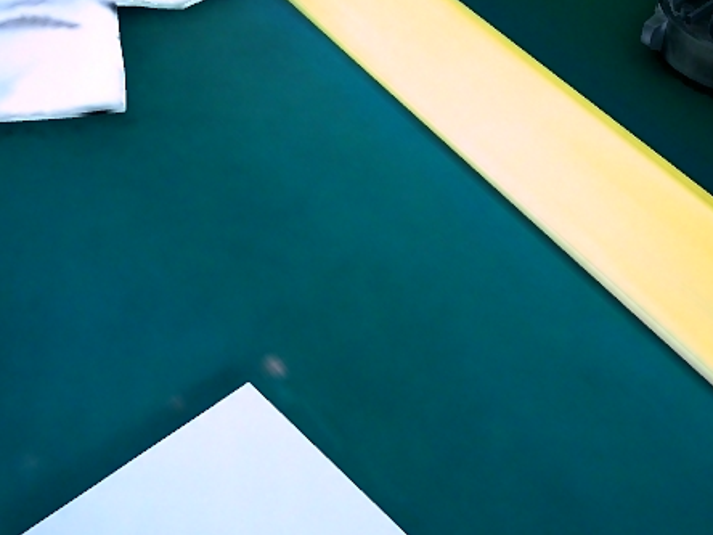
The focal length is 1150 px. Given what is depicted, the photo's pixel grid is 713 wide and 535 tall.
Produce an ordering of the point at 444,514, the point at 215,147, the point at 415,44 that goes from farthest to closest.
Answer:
the point at 415,44 > the point at 215,147 > the point at 444,514

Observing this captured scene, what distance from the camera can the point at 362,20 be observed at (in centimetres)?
30.0

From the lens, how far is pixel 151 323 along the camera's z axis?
0.759 ft

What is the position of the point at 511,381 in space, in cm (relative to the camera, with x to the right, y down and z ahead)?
(3.0, 2.2, 22.0)

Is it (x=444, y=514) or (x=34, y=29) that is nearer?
(x=444, y=514)

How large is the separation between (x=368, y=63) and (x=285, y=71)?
0.069 ft

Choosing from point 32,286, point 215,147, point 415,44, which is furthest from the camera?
point 415,44

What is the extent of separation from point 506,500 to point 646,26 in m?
0.143

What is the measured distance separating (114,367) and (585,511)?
3.67 inches

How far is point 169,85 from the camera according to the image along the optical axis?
0.284m

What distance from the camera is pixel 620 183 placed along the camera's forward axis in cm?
25.6

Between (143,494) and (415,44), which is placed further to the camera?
(415,44)

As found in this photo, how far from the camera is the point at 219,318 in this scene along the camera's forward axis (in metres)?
0.232

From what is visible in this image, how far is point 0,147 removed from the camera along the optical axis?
0.269 m

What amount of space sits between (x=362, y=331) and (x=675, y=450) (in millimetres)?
64

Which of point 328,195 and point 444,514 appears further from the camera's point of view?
point 328,195

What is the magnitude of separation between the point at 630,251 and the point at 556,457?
0.180 ft

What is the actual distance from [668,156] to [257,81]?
10.2 cm

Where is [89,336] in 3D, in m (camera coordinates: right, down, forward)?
(-0.053, 0.014, 0.229)

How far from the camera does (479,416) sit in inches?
8.45

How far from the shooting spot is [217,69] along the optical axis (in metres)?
0.288

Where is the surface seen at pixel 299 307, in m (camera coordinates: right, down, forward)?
(-0.012, 0.008, 0.234)

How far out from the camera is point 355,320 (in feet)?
0.759
